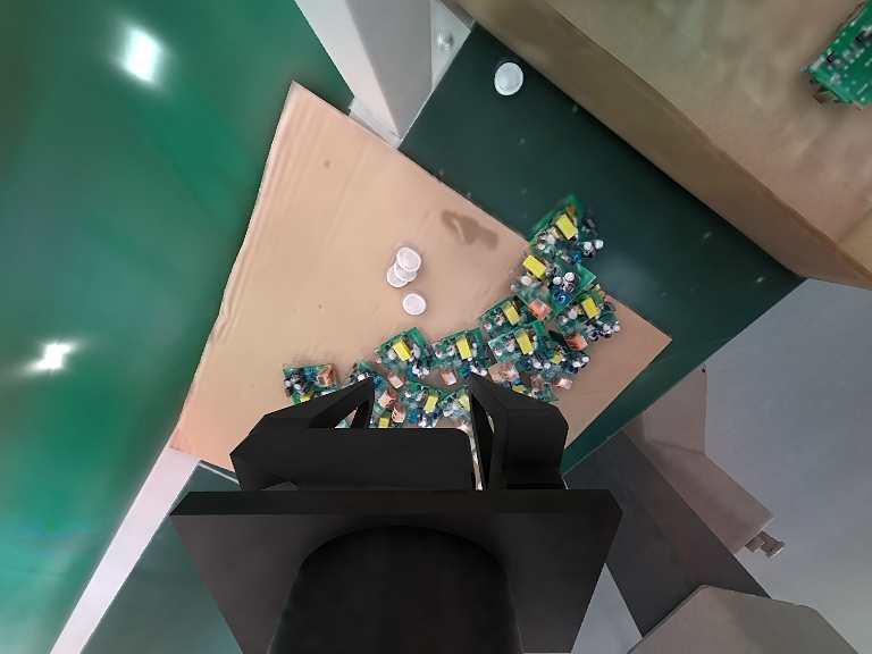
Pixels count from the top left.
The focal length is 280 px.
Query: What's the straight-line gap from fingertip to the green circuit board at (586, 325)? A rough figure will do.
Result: 7 inches
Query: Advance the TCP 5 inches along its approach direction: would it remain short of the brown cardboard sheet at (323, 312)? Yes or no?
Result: no
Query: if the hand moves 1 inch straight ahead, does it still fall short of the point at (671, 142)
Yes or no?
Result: yes
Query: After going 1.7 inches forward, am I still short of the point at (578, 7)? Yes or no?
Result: yes
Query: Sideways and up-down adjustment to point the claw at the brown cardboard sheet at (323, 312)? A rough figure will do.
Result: left: 4 inches, up: 1 inch
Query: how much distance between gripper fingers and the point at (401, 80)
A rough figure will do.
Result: 6 inches
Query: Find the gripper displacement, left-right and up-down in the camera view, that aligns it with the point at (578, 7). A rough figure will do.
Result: right: 4 inches, up: 9 inches
